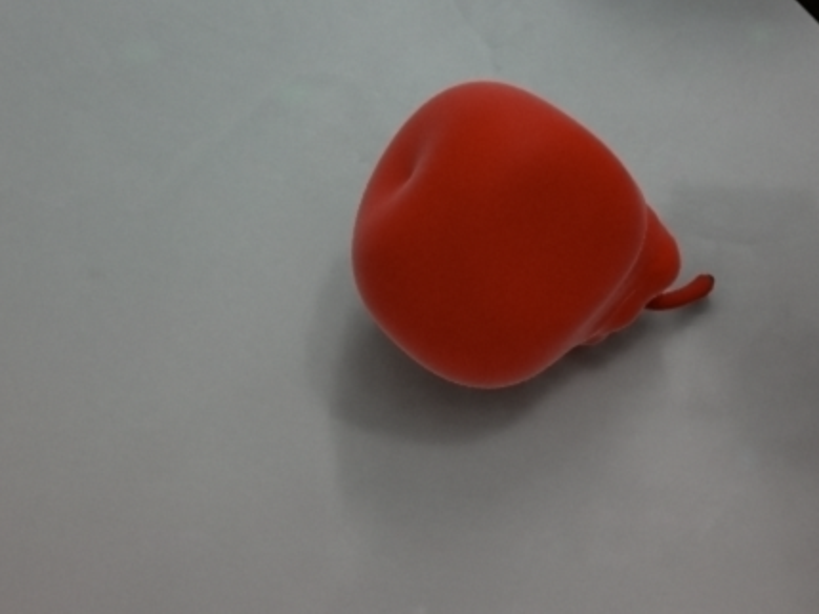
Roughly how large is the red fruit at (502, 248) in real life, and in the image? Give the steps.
True span ≈ 7.6 cm
Endpoints: (391, 337), (618, 157)
Span in the image = √((618 - 391)² + (337 - 157)²) = 290 px
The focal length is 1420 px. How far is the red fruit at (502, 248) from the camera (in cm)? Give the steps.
Distance = focal length × true span / span in the image = 1420 × 7.6 / 290 = 37.2 cm
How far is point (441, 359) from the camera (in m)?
0.373
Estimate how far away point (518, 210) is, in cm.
35.6
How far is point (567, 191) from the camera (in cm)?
36.1
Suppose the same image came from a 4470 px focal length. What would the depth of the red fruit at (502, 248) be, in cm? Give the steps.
Distance = focal length × true span / span in the image = 4470 × 7.6 / 290 = 117.1 cm
